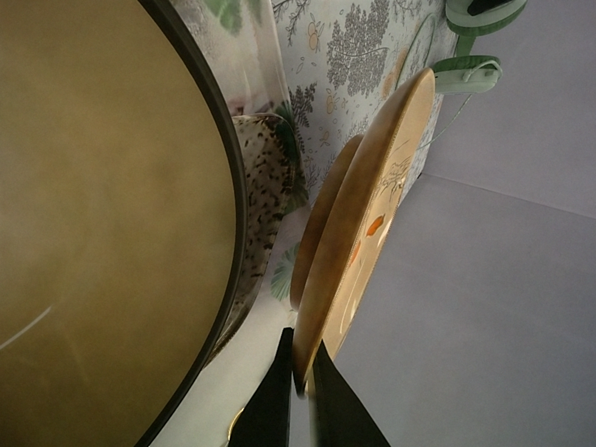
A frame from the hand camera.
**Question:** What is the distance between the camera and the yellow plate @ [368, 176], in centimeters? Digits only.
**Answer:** 10.0

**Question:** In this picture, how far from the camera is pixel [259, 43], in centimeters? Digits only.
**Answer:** 13.4

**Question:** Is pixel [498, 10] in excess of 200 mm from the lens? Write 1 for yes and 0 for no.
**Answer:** 1

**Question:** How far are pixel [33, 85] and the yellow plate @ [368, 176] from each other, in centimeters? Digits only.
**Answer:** 9.6

